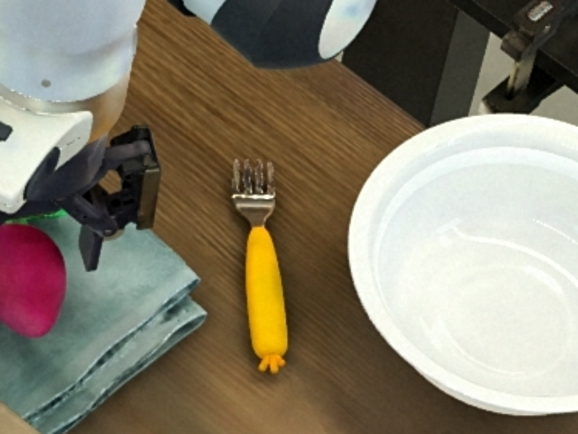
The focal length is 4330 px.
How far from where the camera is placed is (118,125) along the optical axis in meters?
2.62

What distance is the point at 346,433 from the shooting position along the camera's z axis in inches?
99.05

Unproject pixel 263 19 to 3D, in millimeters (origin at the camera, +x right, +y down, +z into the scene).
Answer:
(-13, -102, 2243)

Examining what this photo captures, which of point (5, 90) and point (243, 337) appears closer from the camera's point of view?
point (5, 90)

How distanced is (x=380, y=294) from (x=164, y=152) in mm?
191

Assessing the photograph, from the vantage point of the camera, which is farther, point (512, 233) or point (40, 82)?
point (512, 233)

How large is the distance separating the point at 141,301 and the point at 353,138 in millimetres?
202

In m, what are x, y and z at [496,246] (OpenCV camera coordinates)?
(0.125, 0.018, 2.597)

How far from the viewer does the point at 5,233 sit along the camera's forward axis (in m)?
2.49

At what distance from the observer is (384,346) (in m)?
2.55

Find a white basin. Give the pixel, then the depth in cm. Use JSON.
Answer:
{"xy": [475, 213], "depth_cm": 259.6}

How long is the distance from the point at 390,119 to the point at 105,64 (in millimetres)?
408

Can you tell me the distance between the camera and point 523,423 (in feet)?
8.32

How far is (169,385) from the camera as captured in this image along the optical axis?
8.261 feet

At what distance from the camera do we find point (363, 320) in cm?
256.3

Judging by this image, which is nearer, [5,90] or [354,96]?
[5,90]

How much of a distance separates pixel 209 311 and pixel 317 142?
14.4 cm

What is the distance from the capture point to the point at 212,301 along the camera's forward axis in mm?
2555
